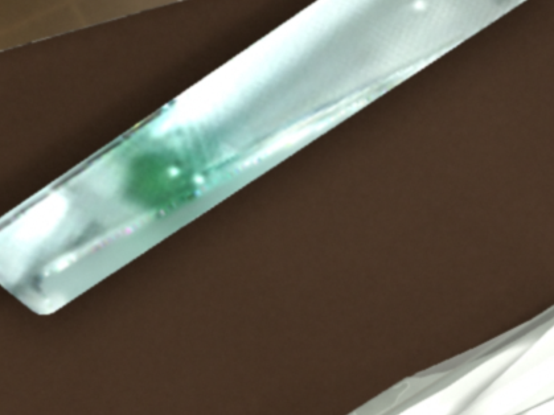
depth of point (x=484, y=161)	17 in
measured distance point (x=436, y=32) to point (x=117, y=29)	3 in
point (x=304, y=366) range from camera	16 in
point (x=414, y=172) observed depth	17 in
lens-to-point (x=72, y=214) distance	15 in
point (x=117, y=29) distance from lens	17 in
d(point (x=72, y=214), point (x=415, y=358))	3 in
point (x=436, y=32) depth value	17 in
